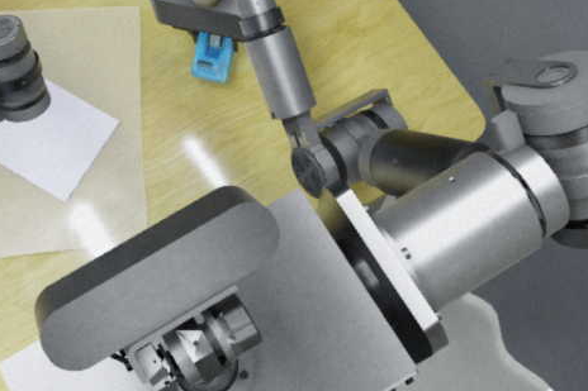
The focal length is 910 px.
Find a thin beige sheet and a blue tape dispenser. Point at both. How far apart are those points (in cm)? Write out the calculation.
Thin beige sheet: pixel (117, 206), depth ≈ 133.6 cm
Blue tape dispenser: pixel (205, 70), depth ≈ 134.1 cm
Difference in the image plane ≈ 23.9 cm
Depth difference = 134.1 − 133.6 = 0.5 cm
Distance = √(difference in the image plane² + depth difference²) = √(23.9² + 0.5²) = 23.9 cm
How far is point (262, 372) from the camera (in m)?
0.687
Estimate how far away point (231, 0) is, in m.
1.212
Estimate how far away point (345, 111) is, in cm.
115.3
